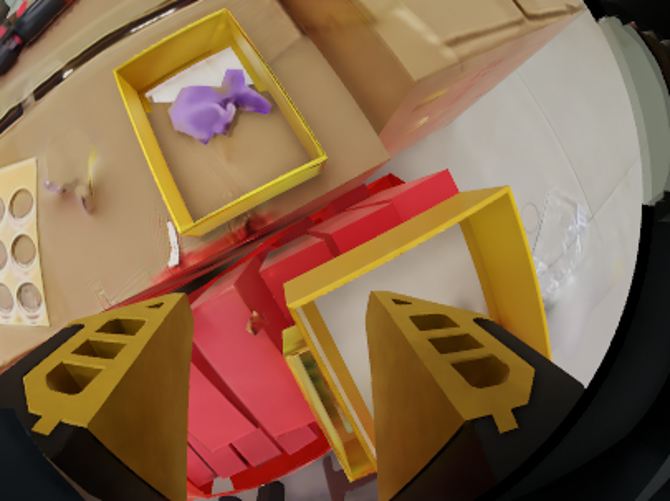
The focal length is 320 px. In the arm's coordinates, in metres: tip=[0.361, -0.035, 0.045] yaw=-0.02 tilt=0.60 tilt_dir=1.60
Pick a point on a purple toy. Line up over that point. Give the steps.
Purple toy: at (210, 101)
Going straight down, the gripper lands at: (287, 272)
Gap right in the image ~ -0.066 m
Gap up in the image ~ 0.148 m
Image right, in the arm's axes = (cos(yaw), sin(yaw)) = (cos(-0.02), sin(-0.02)) = (1.000, -0.020)
Image up, in the arm's axes = (-sin(yaw), cos(yaw)) = (0.020, 1.000)
Move = gap right * image right + gap up * image up = -0.066 * (1.000, -0.020) + 0.148 * (0.020, 1.000) = (-0.063, 0.149) m
New position = tip + move = (0.361, -0.035) + (-0.063, 0.149) = (0.298, 0.114) m
Length of the move = sqrt((-0.063)**2 + 0.149**2) = 0.162 m
Lined up before moving (within 0.02 m)? 0.162 >= 0.02, so no
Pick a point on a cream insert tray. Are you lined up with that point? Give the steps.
Cream insert tray: at (4, 187)
Going straight down, the gripper lands at: (287, 272)
Gap right in the image ~ -0.343 m
Gap up in the image ~ 0.093 m
Image right, in the arm's axes = (cos(yaw), sin(yaw)) = (cos(-0.02), sin(-0.02)) = (1.000, -0.020)
Image up, in the arm's axes = (-sin(yaw), cos(yaw)) = (0.020, 1.000)
Move = gap right * image right + gap up * image up = -0.343 * (1.000, -0.020) + 0.093 * (0.020, 1.000) = (-0.341, 0.100) m
New position = tip + move = (0.361, -0.035) + (-0.341, 0.100) = (0.020, 0.065) m
Length of the move = sqrt((-0.341)**2 + 0.100**2) = 0.355 m
Lined up (within 0.02 m)? 0.355 >= 0.02, so no
